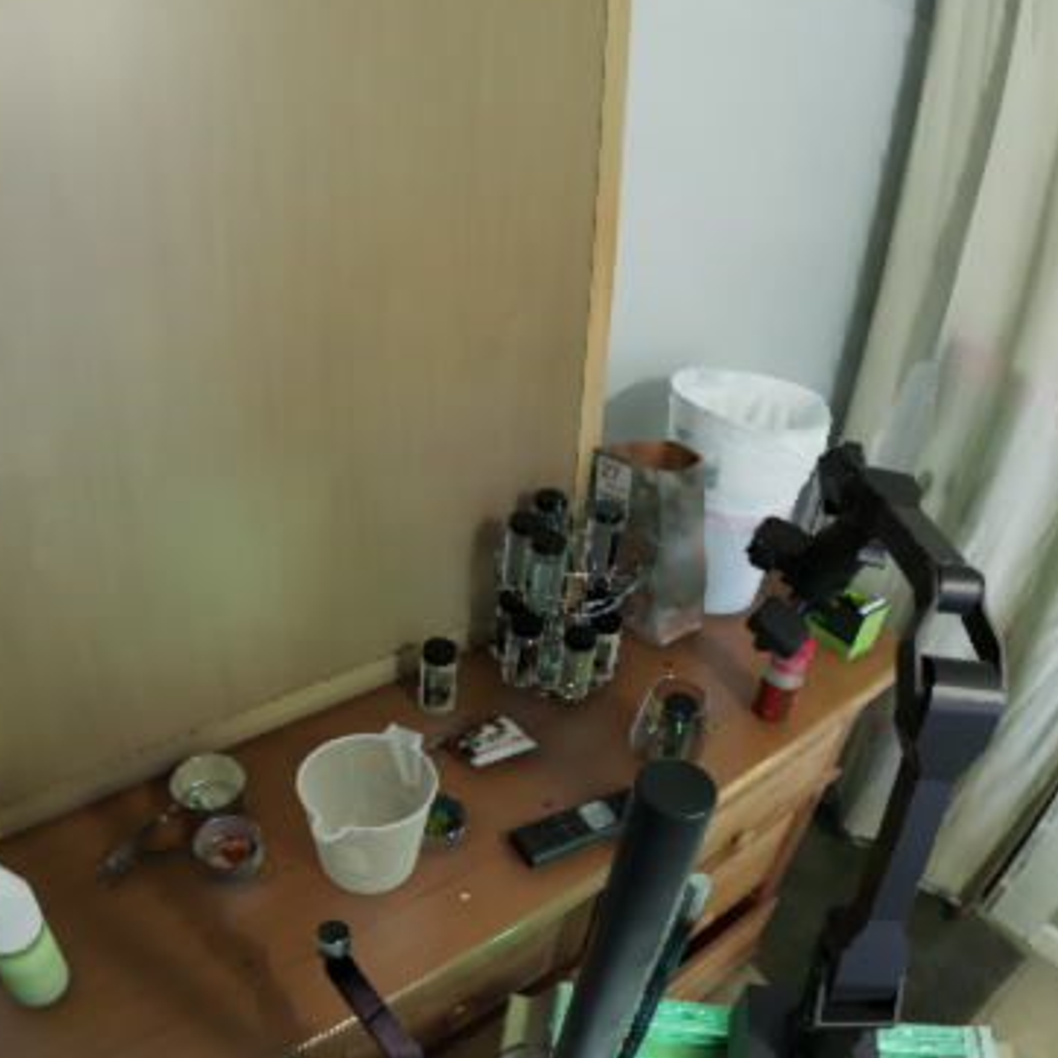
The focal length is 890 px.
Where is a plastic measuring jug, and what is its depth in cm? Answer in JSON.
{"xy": [390, 802], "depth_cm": 93.9}
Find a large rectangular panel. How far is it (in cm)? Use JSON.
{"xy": [39, 130], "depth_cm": 59.6}
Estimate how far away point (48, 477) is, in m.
0.753
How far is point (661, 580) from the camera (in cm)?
121.2
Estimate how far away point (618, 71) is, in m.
0.909
